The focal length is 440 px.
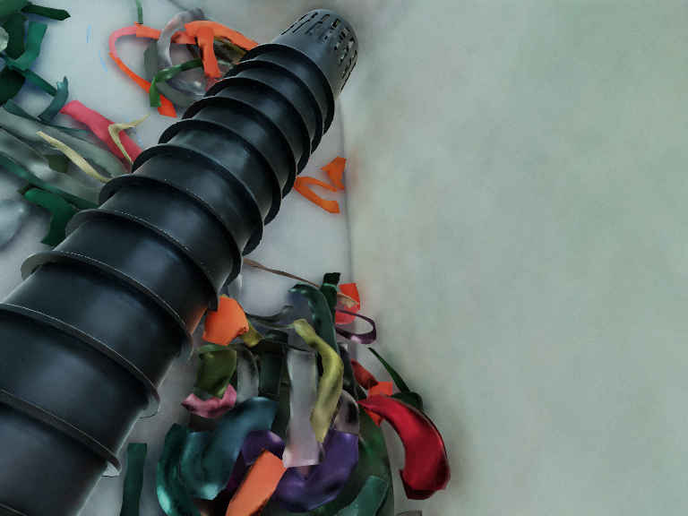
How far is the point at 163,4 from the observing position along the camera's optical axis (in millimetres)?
376

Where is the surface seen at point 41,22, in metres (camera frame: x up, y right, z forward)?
(0.162, -0.209, 0.303)

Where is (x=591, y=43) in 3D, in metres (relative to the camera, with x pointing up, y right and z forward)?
(0.099, 0.114, 0.202)

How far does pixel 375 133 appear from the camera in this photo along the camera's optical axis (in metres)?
0.357

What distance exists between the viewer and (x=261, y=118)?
25.7 centimetres

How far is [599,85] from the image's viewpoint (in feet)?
0.633

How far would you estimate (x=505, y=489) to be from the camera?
18.3cm

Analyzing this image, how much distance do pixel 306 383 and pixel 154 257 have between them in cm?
9.2

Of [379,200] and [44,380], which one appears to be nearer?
[44,380]

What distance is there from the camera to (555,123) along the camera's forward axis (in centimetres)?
20.8

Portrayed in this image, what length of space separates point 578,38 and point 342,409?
0.698 ft

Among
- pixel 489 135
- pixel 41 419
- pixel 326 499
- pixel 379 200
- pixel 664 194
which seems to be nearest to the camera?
pixel 41 419

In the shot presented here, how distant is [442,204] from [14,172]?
236 mm

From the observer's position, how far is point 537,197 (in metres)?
0.207

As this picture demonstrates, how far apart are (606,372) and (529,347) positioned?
0.033 m

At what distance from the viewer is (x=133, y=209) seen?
19.5 centimetres

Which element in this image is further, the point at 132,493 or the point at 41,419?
the point at 132,493
